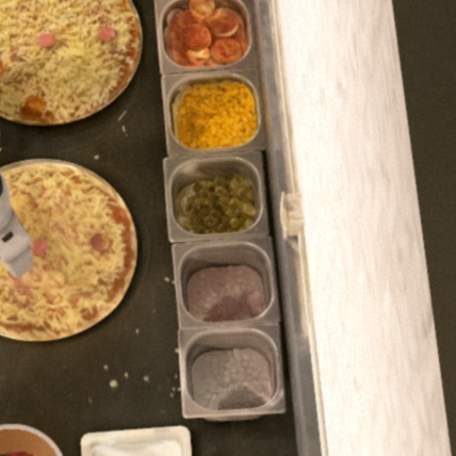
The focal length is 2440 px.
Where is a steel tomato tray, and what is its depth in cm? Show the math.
Pixel: (175, 1)
Opposite edges: (156, 35), (253, 27)
Size in pixels = sqrt((253 - 156)^2 + (35 - 27)^2) = 97 px
Actual size ≈ 17.7 cm
Distance from the camera = focal length * actual size / size in pixels = 2440 * 17.7 / 97 = 445.2 cm
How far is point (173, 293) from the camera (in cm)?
436.6
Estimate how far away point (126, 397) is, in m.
4.294
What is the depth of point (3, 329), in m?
4.334
